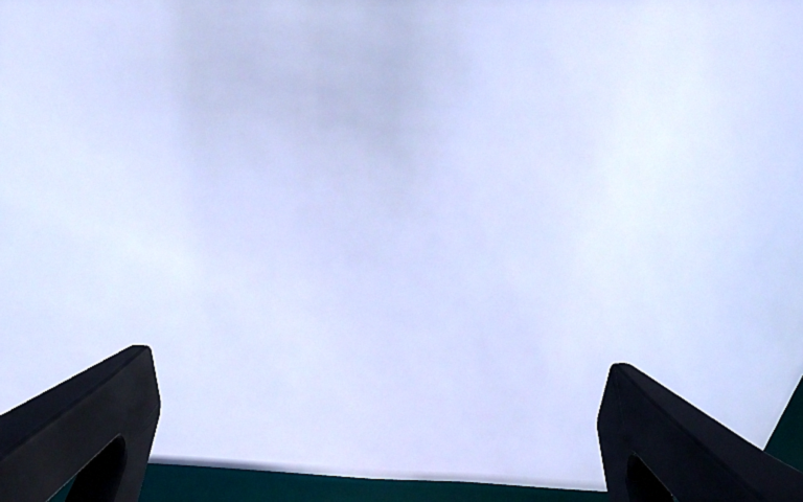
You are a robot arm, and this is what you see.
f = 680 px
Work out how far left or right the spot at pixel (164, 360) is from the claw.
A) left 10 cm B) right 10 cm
A)

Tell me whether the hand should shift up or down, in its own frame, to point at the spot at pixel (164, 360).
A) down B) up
A)

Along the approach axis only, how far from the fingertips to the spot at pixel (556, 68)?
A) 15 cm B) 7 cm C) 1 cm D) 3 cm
A)

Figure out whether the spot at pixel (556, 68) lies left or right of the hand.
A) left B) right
B)

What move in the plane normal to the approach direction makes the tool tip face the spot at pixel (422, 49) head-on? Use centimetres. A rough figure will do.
right 1 cm, up 2 cm

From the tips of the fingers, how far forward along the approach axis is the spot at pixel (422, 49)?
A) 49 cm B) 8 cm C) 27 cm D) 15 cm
D)

